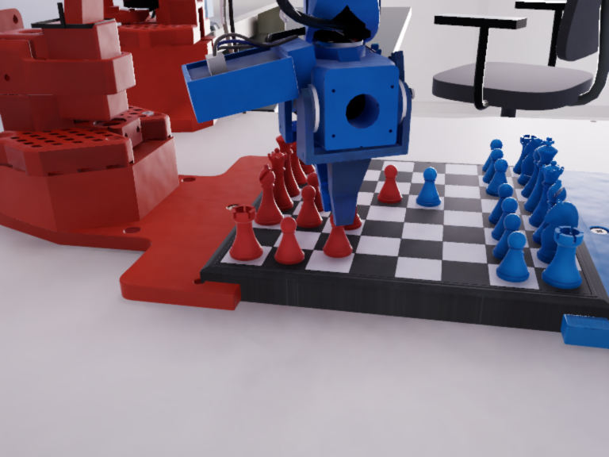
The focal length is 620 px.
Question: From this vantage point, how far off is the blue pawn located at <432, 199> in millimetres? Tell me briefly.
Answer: It's 369mm away.

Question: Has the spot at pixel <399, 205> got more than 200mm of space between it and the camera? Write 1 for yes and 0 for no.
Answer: 1

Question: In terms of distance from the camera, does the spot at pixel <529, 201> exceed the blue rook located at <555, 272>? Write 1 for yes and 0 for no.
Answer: 1

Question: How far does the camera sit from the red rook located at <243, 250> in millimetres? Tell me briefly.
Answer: Estimated at 310mm.

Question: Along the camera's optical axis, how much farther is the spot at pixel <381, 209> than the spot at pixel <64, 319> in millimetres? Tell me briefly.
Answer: 71mm.

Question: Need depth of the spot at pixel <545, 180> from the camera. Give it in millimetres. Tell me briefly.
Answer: Estimated at 335mm.

